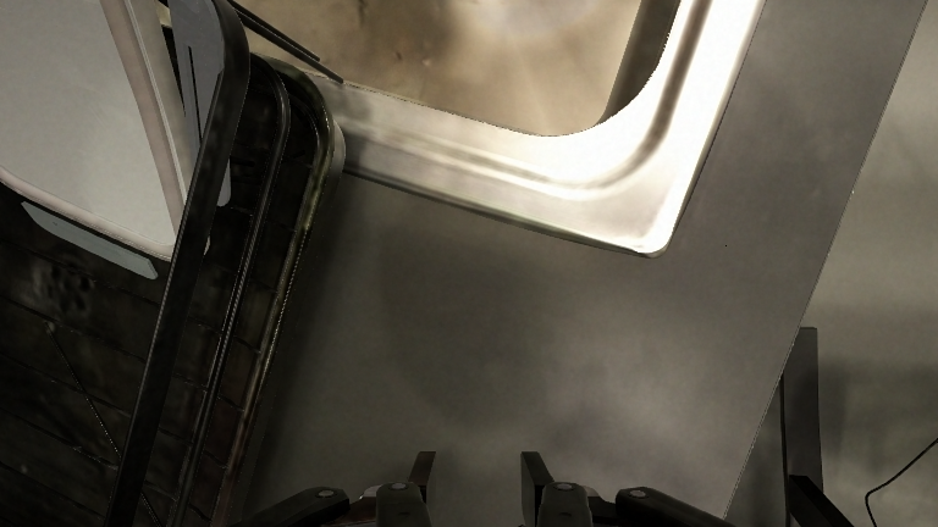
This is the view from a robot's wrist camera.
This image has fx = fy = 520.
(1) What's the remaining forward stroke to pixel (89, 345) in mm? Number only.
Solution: 94
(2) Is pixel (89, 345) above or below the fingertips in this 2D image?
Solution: above
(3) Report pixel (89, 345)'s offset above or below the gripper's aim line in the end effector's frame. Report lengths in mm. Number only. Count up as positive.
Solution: 41
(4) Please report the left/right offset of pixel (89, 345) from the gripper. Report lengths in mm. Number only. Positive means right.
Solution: -210
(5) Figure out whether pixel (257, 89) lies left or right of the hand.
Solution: left
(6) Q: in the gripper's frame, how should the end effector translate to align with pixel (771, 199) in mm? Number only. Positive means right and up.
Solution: 124, 108
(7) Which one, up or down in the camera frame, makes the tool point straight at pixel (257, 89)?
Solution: up
